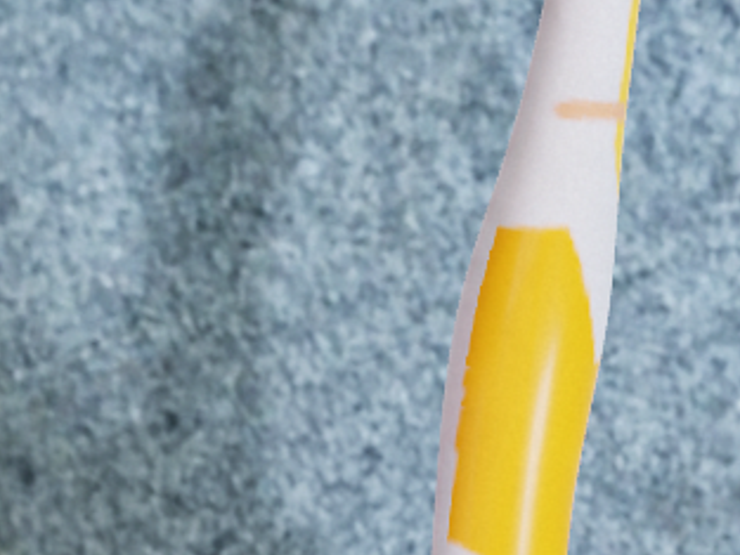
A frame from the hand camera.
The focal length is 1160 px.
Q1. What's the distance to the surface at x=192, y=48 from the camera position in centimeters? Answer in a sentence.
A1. From the viewpoint of this photo, the surface at x=192, y=48 is 12.9 cm away.

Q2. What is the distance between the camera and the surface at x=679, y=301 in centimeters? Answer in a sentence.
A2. The surface at x=679, y=301 is at a depth of 12.9 cm.

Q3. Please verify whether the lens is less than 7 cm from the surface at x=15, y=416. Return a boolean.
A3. false

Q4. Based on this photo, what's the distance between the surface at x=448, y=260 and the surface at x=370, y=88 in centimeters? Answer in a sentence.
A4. The 3D distance between the surface at x=448, y=260 and the surface at x=370, y=88 comes to 2.1 cm.

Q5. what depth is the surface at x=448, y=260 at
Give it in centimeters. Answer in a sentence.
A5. The depth at the surface at x=448, y=260 is 13.0 cm.

